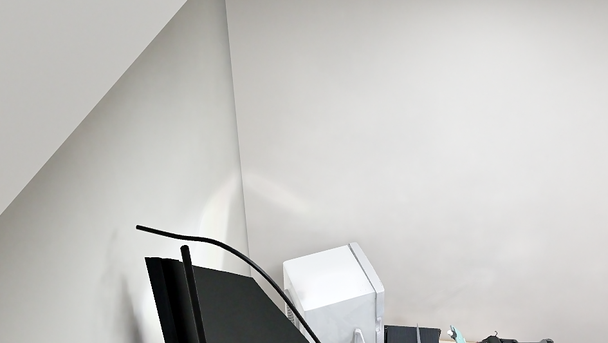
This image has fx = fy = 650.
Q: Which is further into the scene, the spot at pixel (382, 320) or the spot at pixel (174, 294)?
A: The spot at pixel (382, 320)
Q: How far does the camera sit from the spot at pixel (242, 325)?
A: Approx. 1.81 metres
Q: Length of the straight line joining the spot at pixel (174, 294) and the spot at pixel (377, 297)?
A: Approx. 1.23 metres
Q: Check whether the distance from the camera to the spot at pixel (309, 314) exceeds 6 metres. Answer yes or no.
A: No
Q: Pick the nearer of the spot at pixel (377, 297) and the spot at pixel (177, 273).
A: The spot at pixel (177, 273)
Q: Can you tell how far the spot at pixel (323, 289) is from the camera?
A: Approx. 2.85 metres
